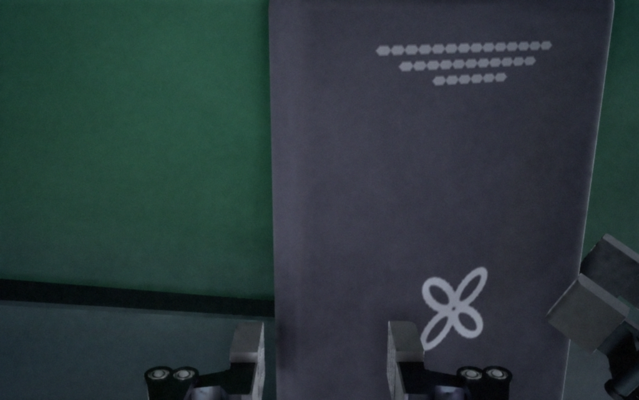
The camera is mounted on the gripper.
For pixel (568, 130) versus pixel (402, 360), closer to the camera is pixel (402, 360).
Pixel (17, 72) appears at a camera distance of 15 centimetres.
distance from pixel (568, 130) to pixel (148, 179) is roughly 14 centimetres
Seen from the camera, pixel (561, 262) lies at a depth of 23 centimetres.
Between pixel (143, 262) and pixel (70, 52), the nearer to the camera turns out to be pixel (70, 52).
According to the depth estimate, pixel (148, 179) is 18 centimetres from the camera.
